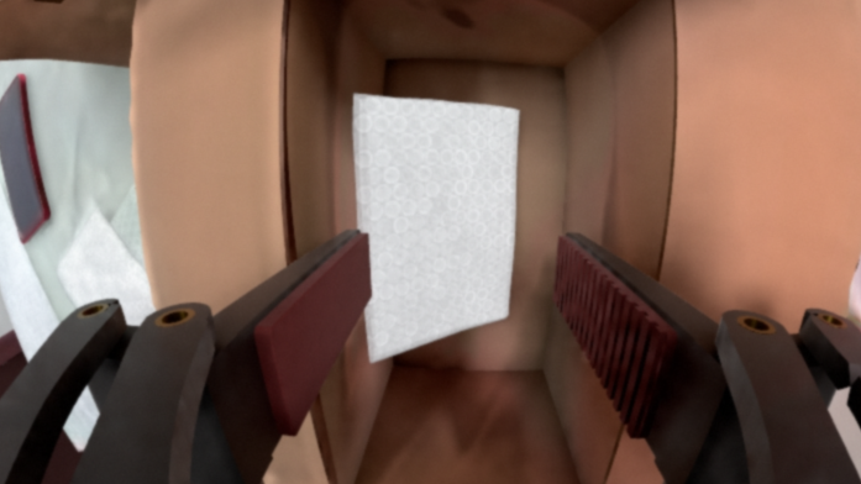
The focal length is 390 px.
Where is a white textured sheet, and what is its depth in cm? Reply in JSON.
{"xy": [455, 167], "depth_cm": 19.4}
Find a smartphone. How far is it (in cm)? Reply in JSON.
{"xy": [24, 212], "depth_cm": 21.6}
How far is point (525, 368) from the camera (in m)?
0.265
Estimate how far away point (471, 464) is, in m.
0.176
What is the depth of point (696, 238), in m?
0.093
